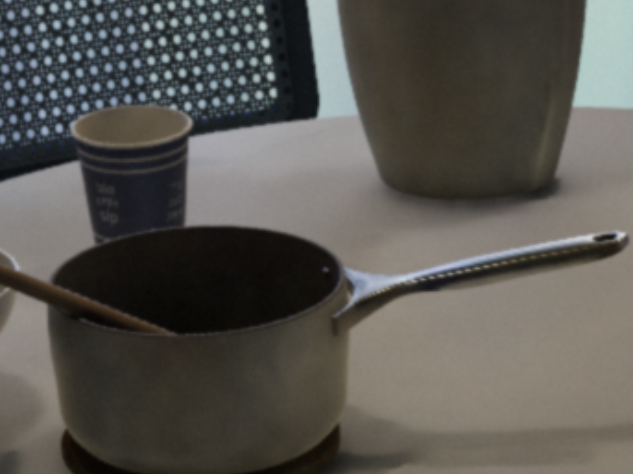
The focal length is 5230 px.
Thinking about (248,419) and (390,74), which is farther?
(390,74)

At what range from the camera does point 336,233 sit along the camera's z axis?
3887 mm

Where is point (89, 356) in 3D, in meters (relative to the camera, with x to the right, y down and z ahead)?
(-0.149, 0.079, 3.424)

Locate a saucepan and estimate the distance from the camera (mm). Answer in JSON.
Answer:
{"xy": [262, 362], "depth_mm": 3405}

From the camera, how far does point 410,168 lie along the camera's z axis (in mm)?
3932

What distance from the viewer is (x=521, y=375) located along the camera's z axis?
3616mm

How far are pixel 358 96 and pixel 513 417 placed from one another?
46.7 centimetres

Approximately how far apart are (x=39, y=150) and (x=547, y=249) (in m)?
1.069

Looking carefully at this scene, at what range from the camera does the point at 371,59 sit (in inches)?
153.95

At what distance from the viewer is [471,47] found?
3879mm

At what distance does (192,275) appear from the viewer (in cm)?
358.6

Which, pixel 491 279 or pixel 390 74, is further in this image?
pixel 390 74

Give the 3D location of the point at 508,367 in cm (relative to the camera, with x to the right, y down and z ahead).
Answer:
(13.3, 9.1, 363.0)

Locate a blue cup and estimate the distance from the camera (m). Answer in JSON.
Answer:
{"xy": [119, 185], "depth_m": 3.773}

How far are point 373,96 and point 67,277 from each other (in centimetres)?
47.2

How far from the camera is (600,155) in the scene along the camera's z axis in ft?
13.165

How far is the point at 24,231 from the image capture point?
392.2 centimetres

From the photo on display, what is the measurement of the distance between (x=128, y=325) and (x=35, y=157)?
3.402 feet
